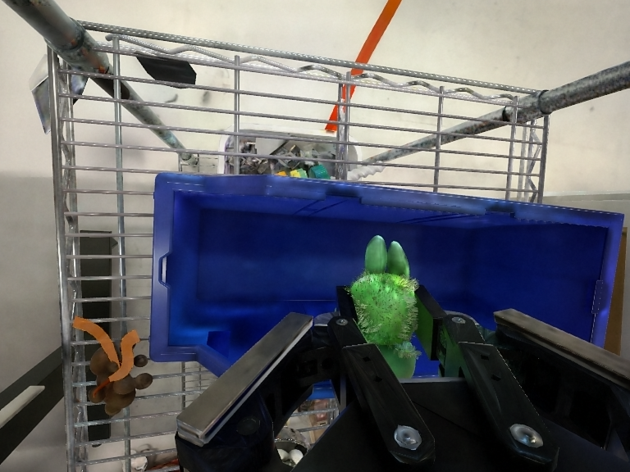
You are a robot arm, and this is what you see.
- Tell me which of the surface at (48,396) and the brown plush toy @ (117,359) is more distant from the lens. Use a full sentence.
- Checking the surface at (48,396) against the brown plush toy @ (117,359), the farther from the camera turns out to be the surface at (48,396).
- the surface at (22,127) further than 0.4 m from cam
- yes
